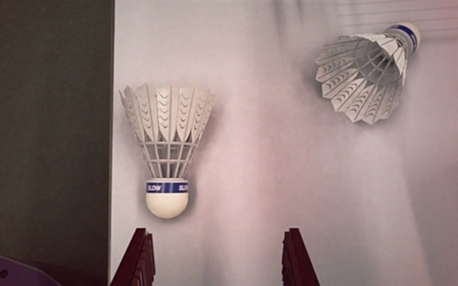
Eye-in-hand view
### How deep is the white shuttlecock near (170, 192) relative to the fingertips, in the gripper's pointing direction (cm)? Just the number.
6.7

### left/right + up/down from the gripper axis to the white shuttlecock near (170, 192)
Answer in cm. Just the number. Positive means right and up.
(-3.0, -1.1)

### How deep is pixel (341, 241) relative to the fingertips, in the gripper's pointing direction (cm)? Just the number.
6.9

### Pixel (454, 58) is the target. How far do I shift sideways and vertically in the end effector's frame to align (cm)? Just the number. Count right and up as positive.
(17.4, 4.9)

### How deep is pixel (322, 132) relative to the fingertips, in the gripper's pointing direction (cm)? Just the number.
12.1

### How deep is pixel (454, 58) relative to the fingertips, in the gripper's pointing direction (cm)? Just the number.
16.3

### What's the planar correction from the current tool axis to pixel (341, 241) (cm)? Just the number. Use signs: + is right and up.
(7.6, -4.7)

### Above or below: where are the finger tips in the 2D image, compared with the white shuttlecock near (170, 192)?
Below.

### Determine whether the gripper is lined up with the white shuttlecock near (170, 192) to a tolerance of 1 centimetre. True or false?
False.

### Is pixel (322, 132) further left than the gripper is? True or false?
False.

